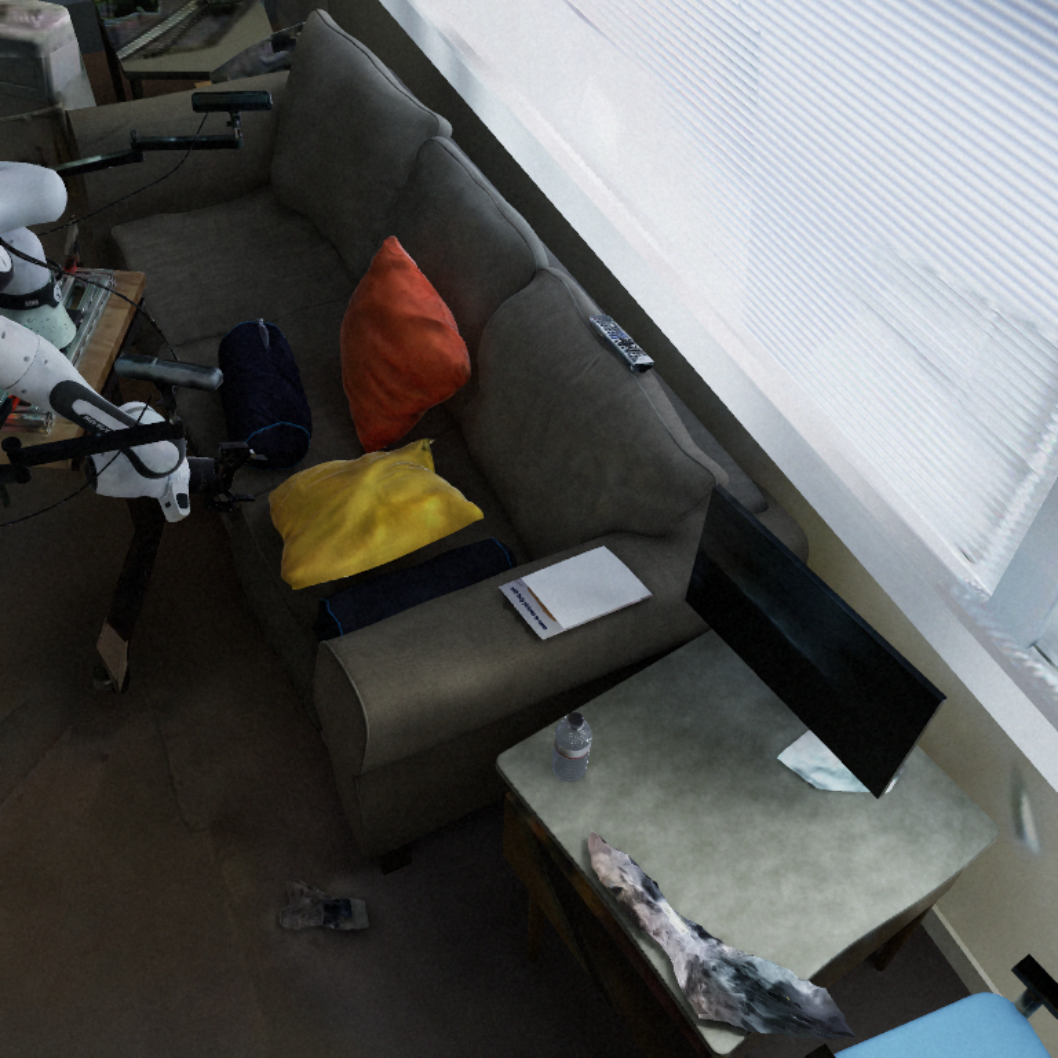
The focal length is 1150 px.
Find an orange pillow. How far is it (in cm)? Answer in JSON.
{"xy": [411, 335], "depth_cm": 254.3}
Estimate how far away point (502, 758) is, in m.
2.03
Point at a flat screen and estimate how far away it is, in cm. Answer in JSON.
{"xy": [897, 704], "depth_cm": 168.9}
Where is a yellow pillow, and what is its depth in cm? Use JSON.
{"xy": [394, 514], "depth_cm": 225.9}
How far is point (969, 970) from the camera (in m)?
2.39
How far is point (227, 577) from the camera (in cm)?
305.7
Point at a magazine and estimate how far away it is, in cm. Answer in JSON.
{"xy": [595, 571], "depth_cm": 210.9}
